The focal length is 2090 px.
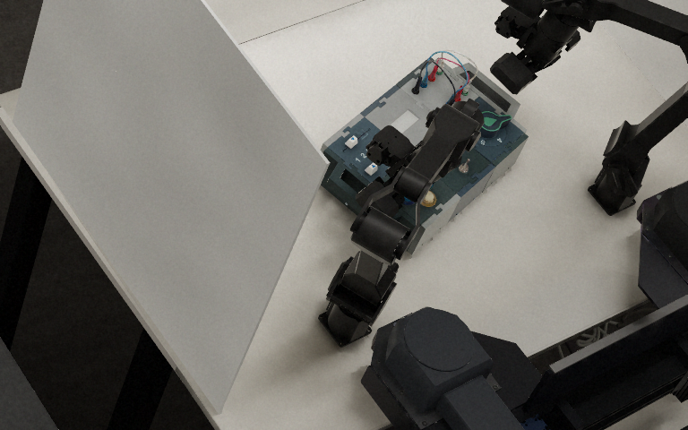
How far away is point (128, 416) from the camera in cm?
347.1

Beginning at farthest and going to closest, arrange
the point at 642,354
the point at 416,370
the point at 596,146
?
1. the point at 596,146
2. the point at 642,354
3. the point at 416,370

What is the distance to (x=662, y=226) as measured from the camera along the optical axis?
3419mm

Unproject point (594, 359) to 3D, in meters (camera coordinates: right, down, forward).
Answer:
(0.378, 0.219, 3.159)

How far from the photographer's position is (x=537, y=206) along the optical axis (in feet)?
11.651

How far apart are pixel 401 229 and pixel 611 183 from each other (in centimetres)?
68.8

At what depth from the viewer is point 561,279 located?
3470 millimetres

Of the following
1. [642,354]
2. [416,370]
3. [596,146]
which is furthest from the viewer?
[596,146]

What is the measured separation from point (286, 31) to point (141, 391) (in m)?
0.689

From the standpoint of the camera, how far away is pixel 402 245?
9.667 feet

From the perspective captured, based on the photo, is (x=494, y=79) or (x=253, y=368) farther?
(x=494, y=79)

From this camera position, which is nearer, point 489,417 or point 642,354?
point 489,417

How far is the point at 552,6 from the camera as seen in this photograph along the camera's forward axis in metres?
3.296

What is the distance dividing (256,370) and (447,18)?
2.884 ft

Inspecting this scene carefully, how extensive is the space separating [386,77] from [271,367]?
26.16 inches

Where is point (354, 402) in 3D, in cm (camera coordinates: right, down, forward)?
(1.6, 28.8, 320.9)

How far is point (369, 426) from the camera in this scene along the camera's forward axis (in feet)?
10.466

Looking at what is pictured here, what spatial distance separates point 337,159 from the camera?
11.073 feet

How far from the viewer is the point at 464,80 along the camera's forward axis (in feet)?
11.677

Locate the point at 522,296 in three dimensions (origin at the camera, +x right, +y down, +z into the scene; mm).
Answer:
(293, 133, 3426)

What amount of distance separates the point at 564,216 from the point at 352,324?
1.679 feet

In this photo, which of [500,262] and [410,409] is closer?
[410,409]

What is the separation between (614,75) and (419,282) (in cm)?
65.9
